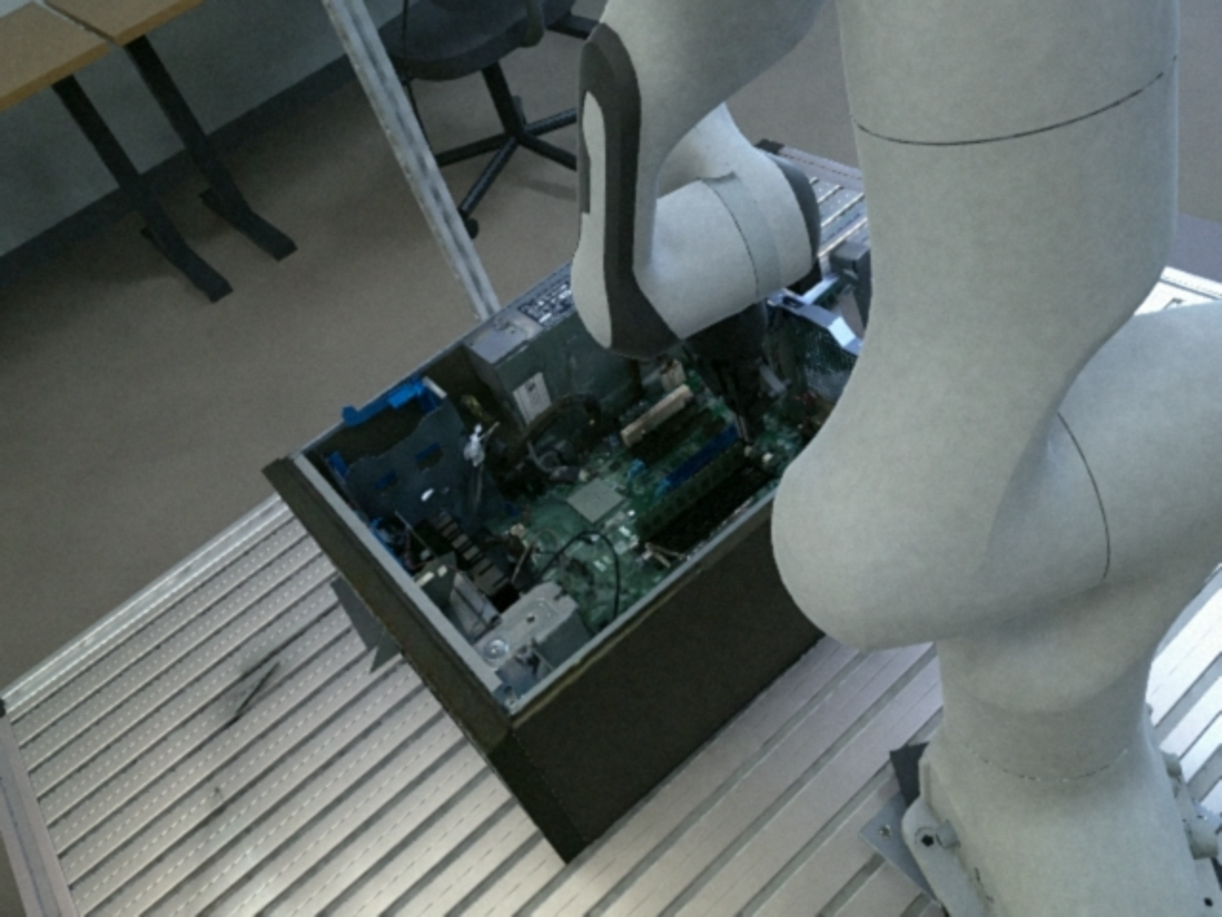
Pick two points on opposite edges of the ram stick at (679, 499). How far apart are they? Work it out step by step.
Physical size ≈ 13.3 cm
Edges: (637, 533), (744, 450)
Size in the image = √((744 − 637)² + (533 − 450)²) = 135 px
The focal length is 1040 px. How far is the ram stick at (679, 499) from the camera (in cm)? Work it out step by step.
Distance from the camera = focal length × physical size / size in the image = 1040 × 13.3 / 135 = 102.5 cm
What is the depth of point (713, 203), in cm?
70.3
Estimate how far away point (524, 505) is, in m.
1.035
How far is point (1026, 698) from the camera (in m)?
0.534
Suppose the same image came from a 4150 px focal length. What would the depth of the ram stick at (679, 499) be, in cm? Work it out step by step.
Distance from the camera = focal length × physical size / size in the image = 4150 × 13.3 / 135 = 408.9 cm
